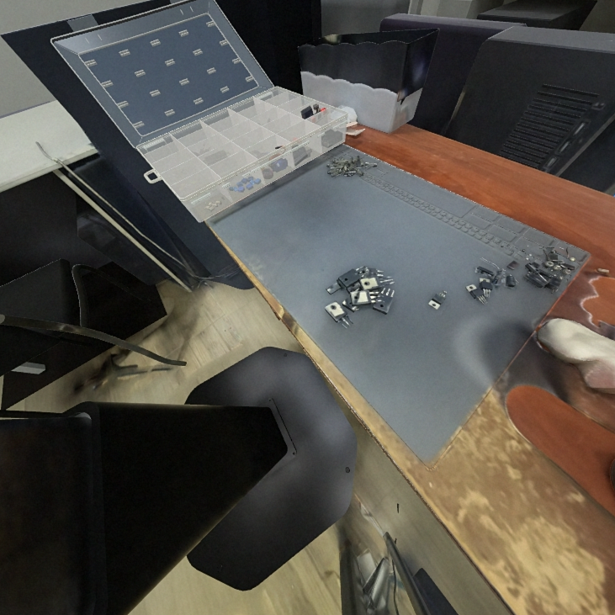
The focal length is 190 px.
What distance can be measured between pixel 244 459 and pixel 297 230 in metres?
0.372

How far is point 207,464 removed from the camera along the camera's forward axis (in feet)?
0.774

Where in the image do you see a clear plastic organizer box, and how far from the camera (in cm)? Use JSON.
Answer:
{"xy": [234, 162], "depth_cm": 32.8}

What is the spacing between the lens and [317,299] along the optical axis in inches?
8.85

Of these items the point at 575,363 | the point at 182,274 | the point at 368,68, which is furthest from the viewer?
the point at 182,274

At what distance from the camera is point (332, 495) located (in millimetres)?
503

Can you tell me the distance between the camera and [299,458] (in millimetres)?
550

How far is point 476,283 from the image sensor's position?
211 millimetres

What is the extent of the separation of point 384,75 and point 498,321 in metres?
0.442

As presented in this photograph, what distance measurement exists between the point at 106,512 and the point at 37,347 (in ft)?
2.289

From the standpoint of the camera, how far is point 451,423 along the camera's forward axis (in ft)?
0.508

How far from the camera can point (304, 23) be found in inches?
22.85

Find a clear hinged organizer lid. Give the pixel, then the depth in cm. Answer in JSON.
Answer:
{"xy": [173, 42], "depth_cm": 42.2}

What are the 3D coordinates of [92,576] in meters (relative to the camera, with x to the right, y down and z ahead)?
(-0.127, 0.161, 0.117)

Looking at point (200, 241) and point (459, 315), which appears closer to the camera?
point (459, 315)

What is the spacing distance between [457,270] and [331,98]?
1.569 feet

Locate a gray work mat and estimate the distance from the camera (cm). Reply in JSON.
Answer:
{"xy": [449, 378], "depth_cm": 17.0}

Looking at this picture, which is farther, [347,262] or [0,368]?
[0,368]

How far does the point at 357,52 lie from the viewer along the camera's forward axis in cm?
34.2

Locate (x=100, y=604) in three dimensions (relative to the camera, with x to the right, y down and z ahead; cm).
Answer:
(-11.6, 16.8, 11.0)
